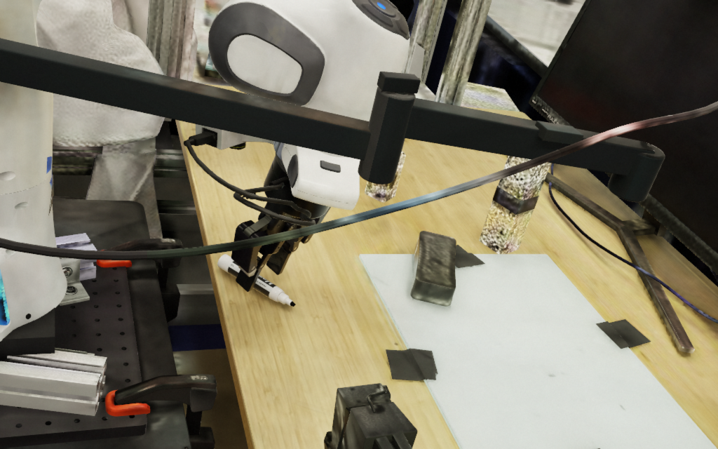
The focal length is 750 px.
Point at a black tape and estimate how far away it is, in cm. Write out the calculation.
Position in the image: (425, 362)
Edges: (389, 365), (435, 363)
Size in the image = sqrt((435 - 389)^2 + (365 - 363)^2) = 46 px
Physical size ≈ 5.2 cm
Distance = focal length * physical size / size in the image = 750 * 5.2 / 46 = 84.8 cm
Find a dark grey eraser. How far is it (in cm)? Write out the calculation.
Position in the image: (442, 275)
Edges: (413, 266), (455, 270)
Size in the image = sqrt((455 - 413)^2 + (270 - 266)^2) = 42 px
Physical size ≈ 5.5 cm
Distance = focal length * physical size / size in the image = 750 * 5.5 / 42 = 98.2 cm
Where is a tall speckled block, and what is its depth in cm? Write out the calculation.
Position in the image: (500, 222)
Edges: (493, 197), (532, 211)
Size in the image = sqrt((532 - 493)^2 + (211 - 197)^2) = 41 px
Physical size ≈ 6.1 cm
Distance = focal length * physical size / size in the image = 750 * 6.1 / 41 = 111.6 cm
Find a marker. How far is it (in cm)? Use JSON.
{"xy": [268, 290], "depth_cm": 87.2}
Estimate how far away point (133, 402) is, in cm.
73.7
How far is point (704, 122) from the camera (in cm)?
110.1
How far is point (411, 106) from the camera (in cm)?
44.5
